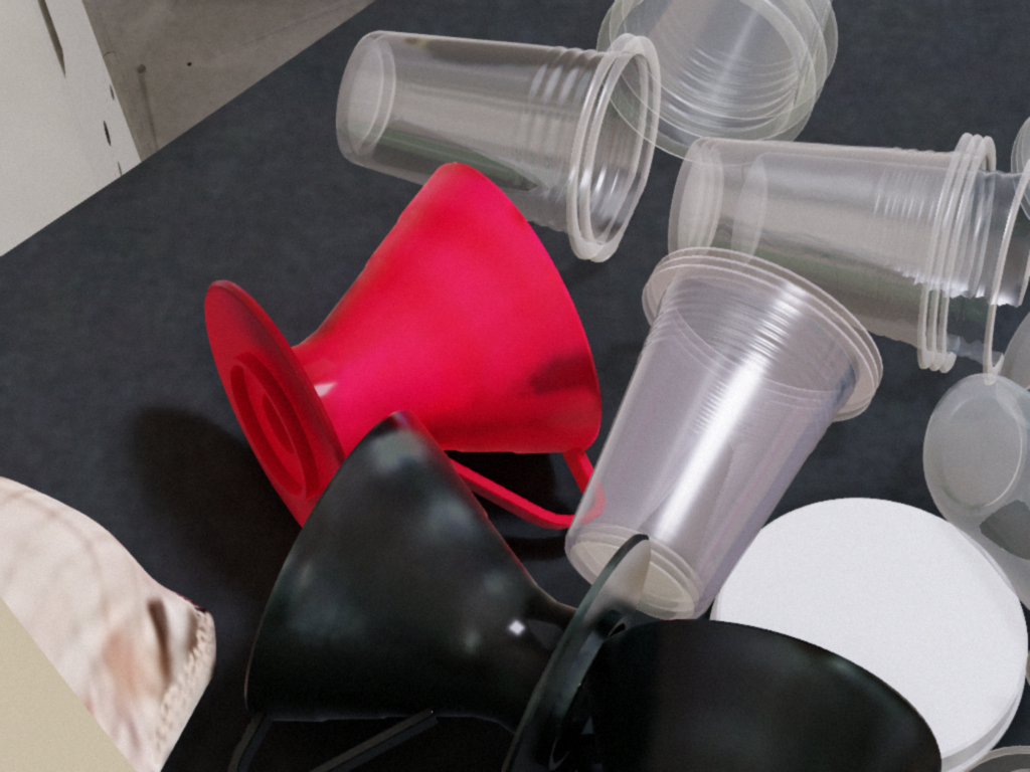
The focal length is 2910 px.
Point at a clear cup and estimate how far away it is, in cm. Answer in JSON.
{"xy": [552, 159], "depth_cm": 83.7}
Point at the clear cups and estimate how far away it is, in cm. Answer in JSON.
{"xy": [766, 387], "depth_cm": 78.5}
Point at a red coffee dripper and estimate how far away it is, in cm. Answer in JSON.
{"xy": [439, 321], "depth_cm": 76.9}
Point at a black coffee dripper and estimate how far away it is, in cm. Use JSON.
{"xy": [361, 644], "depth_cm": 72.0}
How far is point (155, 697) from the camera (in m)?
0.74
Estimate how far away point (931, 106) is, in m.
0.91
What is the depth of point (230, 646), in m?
0.79
